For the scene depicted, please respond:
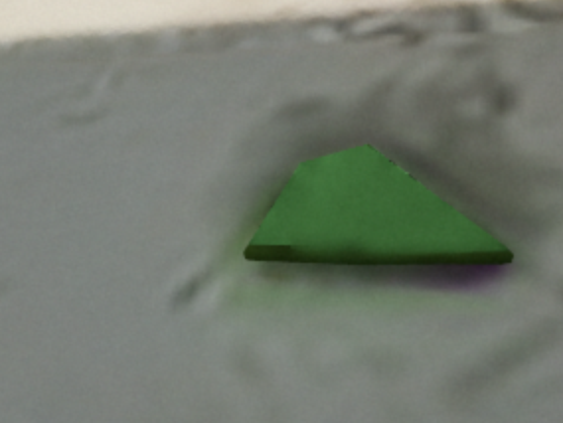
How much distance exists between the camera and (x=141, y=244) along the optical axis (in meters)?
0.09

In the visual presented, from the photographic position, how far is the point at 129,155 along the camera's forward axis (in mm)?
98

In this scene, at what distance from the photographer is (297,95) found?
100mm

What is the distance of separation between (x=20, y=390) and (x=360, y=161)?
0.174 feet

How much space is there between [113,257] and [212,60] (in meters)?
0.04

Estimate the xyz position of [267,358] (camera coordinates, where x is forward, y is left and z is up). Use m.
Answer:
(0.073, 0.002, -0.018)

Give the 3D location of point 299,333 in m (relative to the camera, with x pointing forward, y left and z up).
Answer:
(0.075, -0.002, -0.015)

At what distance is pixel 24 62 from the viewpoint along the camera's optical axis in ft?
0.39

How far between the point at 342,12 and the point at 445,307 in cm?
5.8

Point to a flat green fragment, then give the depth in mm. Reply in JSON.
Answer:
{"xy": [372, 190], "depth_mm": 81}

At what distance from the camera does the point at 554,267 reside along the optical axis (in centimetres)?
7.6

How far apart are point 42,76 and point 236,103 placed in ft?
0.13

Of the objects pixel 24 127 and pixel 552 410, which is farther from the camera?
pixel 24 127

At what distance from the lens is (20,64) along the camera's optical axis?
117 millimetres

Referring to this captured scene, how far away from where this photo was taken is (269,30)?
11.1cm

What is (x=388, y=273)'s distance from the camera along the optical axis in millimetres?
78
